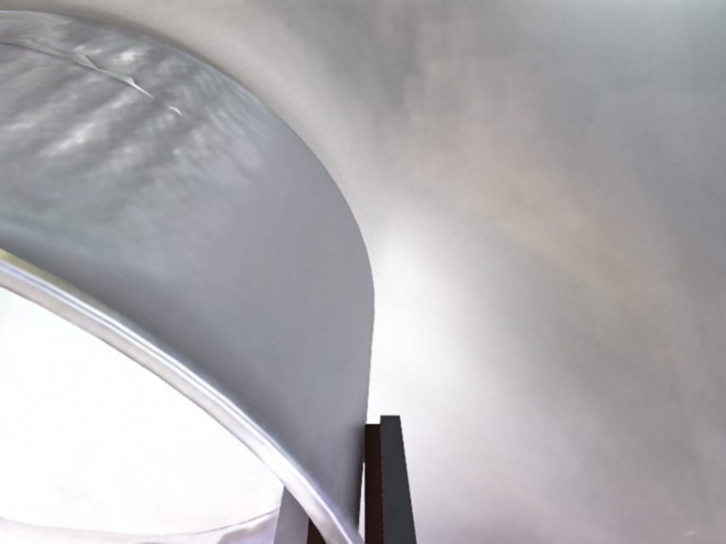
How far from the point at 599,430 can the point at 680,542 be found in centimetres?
8.0

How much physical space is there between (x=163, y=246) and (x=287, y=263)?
27 mm

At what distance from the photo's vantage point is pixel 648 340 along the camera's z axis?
0.20 metres

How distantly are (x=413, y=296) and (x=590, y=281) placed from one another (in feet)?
0.17

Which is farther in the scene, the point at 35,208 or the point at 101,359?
the point at 101,359

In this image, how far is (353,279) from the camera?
0.447ft

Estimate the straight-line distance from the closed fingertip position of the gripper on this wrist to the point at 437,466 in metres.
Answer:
0.12

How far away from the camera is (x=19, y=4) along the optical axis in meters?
0.15

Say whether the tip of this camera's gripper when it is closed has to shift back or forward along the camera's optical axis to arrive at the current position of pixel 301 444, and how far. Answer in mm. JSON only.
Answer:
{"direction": "back", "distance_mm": 41}

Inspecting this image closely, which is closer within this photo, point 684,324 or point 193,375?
point 193,375

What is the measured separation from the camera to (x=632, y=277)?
0.19 meters

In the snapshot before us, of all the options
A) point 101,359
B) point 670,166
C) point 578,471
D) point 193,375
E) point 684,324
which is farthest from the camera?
point 578,471

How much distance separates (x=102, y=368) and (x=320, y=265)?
0.06 metres

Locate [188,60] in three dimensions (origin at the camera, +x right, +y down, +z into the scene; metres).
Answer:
(-0.035, -0.042, 0.131)

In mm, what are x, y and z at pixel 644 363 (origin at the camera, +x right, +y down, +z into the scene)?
(89, 29, 207)

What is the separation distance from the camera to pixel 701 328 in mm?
199

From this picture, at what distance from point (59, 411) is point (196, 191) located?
0.09m

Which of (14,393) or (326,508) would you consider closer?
(326,508)

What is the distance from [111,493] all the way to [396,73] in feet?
0.43

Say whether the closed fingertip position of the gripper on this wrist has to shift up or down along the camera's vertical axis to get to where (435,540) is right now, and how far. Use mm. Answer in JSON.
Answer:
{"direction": "down", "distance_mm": 72}

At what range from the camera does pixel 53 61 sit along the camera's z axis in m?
0.11

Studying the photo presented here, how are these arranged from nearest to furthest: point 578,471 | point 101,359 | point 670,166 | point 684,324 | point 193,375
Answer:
point 193,375
point 101,359
point 670,166
point 684,324
point 578,471

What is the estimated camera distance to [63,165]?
0.09 m

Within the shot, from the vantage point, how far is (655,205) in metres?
0.17

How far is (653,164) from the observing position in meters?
0.17

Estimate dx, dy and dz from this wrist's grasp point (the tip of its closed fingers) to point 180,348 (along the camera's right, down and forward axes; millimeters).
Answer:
(-18, -26, -53)

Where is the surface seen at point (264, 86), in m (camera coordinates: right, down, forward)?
(-0.024, -0.044, 0.156)
